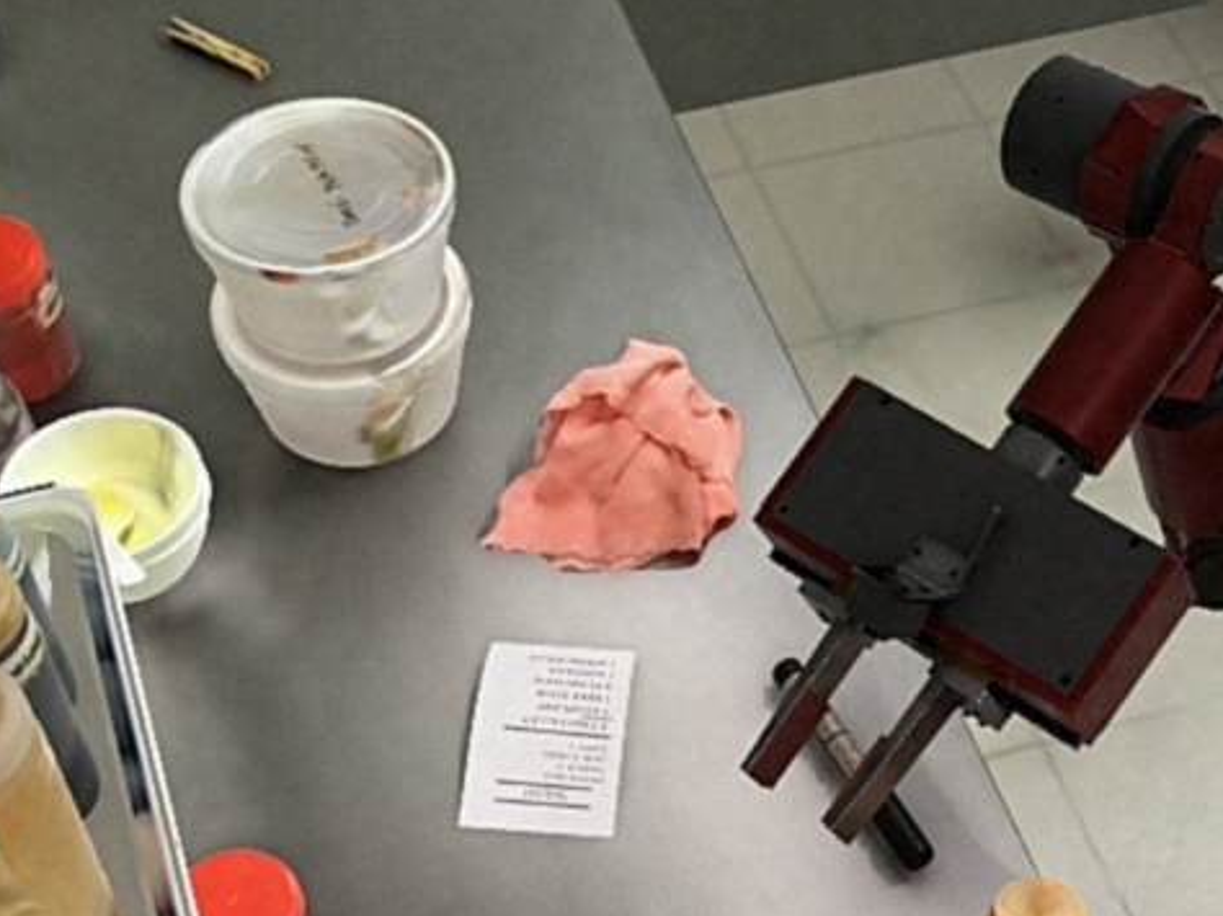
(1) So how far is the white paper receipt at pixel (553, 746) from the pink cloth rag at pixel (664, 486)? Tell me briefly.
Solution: Approximately 6.8 in.
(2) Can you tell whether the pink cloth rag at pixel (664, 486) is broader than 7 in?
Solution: nope
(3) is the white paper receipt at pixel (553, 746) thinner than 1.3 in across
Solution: nope
